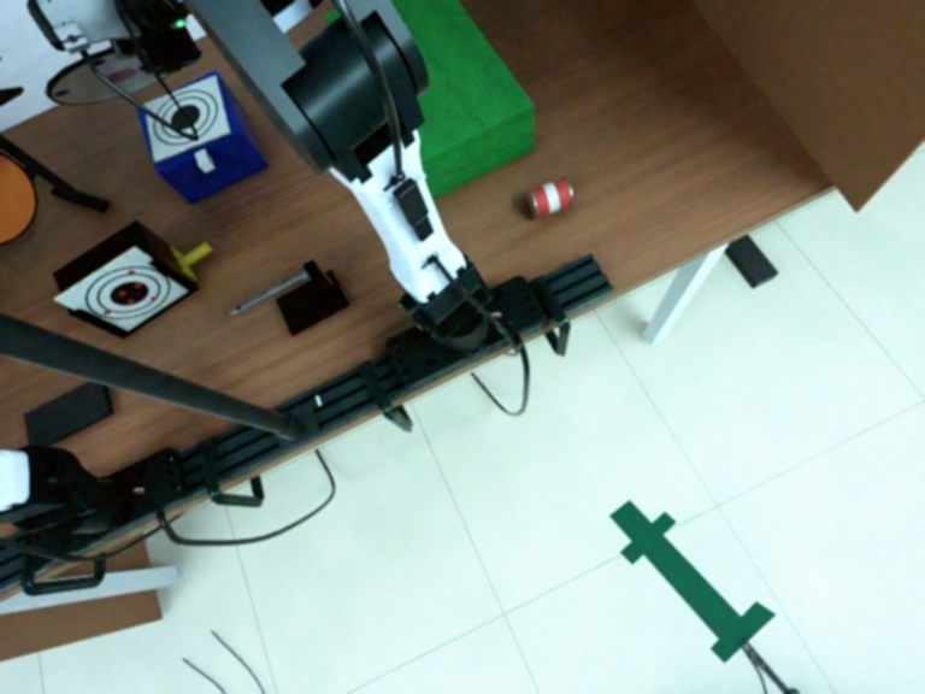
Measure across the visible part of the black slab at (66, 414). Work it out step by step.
Actual size: about 12.4 cm
Edge pixels: (27, 434), (109, 394)
Apparent size = sqrt((109 - 27)^2 + (434 - 394)^2) = 91 px
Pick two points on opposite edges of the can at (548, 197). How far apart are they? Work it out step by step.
Actual size: about 6.1 cm
Edge pixels: (529, 204), (572, 190)
Apparent size = sqrt((572 - 529)^2 + (204 - 190)^2) = 45 px
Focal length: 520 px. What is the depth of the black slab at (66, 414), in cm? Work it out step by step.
Distance = focal length * actual size / apparent size = 520 * 12.4 / 91 = 70.9 cm
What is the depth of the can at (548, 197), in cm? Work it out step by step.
Distance = focal length * actual size / apparent size = 520 * 6.1 / 45 = 70.5 cm
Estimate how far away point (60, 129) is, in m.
0.94
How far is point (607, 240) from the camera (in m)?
0.72
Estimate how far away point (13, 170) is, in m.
0.75
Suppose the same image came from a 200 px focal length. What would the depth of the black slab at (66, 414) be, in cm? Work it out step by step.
Distance = focal length * actual size / apparent size = 200 * 12.4 / 91 = 27.3 cm
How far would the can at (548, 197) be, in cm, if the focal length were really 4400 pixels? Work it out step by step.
Distance = focal length * actual size / apparent size = 4400 * 6.1 / 45 = 596.4 cm
